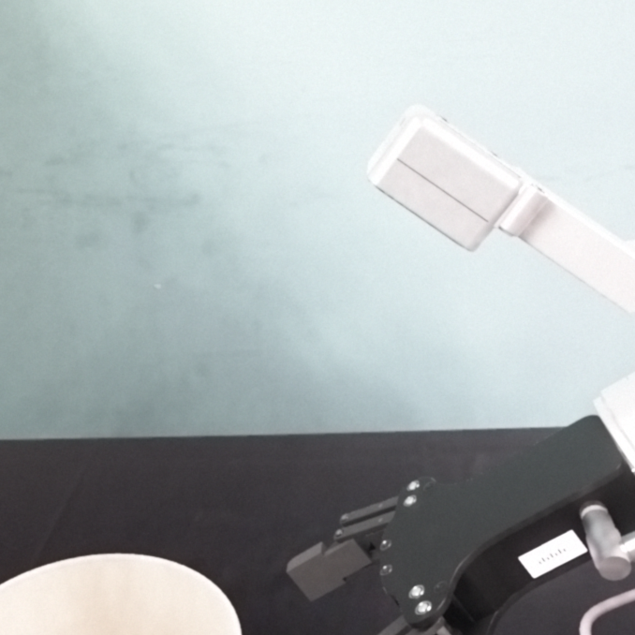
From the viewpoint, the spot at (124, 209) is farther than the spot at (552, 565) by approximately 626 millimetres.
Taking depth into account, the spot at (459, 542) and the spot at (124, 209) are 702 millimetres apart.
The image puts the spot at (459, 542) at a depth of 314 millimetres.
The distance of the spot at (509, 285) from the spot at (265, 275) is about 262 millimetres.
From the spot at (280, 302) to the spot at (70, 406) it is 286 millimetres.
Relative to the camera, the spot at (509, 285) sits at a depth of 954 millimetres.
